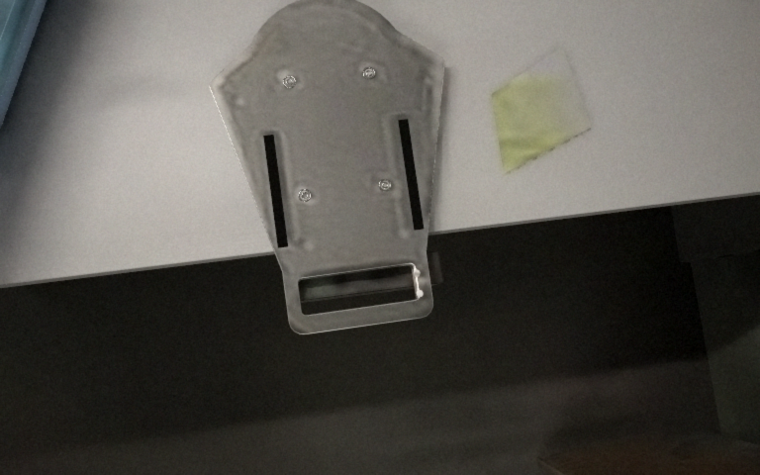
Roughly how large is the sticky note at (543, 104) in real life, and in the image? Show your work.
Actual size: about 8.3 cm
Edges: (496, 129), (576, 87)
Size in pixels = sqrt((576 - 496)^2 + (129 - 87)^2) = 90 px
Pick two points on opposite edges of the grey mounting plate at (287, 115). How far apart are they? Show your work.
Actual size: about 16.1 cm
Edges: (240, 167), (434, 167)
Size in pixels = 434 - 240 = 194 px
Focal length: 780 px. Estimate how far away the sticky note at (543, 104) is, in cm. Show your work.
Distance = focal length * actual size / size in pixels = 780 * 8.3 / 90 = 71.9 cm
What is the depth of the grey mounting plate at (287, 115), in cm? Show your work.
Distance = focal length * actual size / size in pixels = 780 * 16.1 / 194 = 64.7 cm
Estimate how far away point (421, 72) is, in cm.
66.7
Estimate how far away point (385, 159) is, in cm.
65.6
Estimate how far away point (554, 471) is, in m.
1.216
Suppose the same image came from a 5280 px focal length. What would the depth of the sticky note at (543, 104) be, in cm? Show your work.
Distance = focal length * actual size / size in pixels = 5280 * 8.3 / 90 = 486.9 cm
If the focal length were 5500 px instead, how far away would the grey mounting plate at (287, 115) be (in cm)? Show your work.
Distance = focal length * actual size / size in pixels = 5500 * 16.1 / 194 = 456.4 cm
